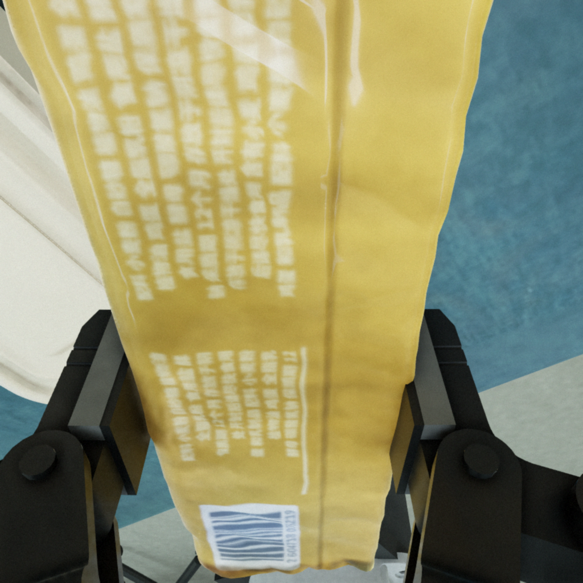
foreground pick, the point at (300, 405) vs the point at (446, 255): point at (300, 405)
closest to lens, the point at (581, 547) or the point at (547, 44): point at (581, 547)
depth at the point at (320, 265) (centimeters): 7.2
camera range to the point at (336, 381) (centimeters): 9.0
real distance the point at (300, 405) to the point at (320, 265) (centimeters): 3.2
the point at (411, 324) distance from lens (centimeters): 8.0
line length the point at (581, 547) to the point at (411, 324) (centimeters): 3.8
